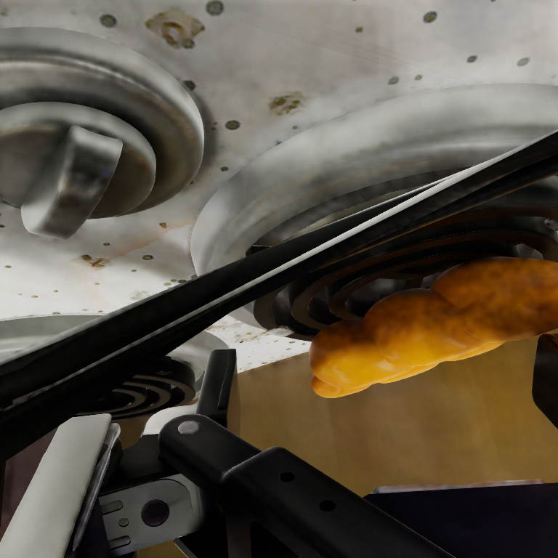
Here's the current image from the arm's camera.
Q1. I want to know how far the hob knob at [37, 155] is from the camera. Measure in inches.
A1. Roughly 4.0 in.

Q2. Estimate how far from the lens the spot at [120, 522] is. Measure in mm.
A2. That's 104 mm.

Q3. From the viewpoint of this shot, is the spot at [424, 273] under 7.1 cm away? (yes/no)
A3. no

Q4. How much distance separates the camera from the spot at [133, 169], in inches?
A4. Somewhere near 4.2 in.

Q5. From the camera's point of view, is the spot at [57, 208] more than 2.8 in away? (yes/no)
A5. yes

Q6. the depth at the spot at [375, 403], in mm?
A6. Somewhere near 249 mm.

